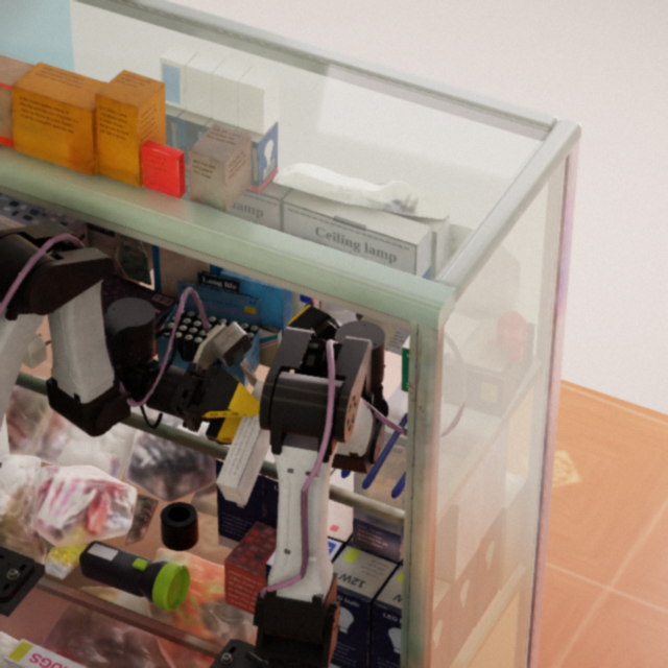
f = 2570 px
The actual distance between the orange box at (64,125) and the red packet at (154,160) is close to 0.1 metres.
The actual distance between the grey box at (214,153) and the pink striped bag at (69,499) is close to 0.8 metres.
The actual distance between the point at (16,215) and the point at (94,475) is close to 0.4 metres.
